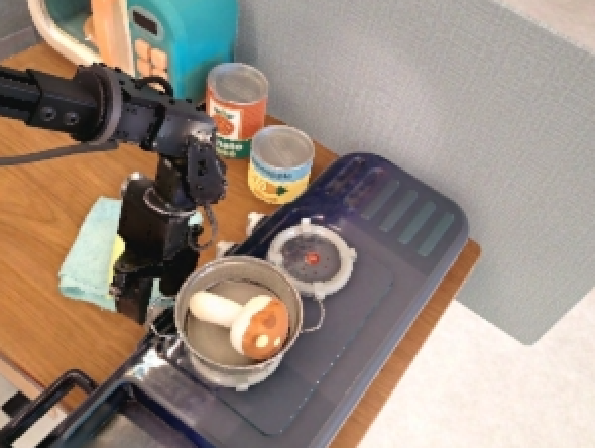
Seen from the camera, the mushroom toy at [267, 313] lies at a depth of 436 millimeters.
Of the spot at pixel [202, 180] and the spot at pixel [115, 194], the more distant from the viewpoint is the spot at pixel [115, 194].
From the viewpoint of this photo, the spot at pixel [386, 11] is 558 millimeters away.
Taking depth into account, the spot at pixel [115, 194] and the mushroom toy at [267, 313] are 265 millimeters apart.
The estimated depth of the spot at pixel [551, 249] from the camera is 599 millimeters.
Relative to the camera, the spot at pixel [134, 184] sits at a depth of 464 millimeters.
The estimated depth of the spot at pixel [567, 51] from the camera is 473 millimeters.
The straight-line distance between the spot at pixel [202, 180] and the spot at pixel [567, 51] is 319 millimeters.
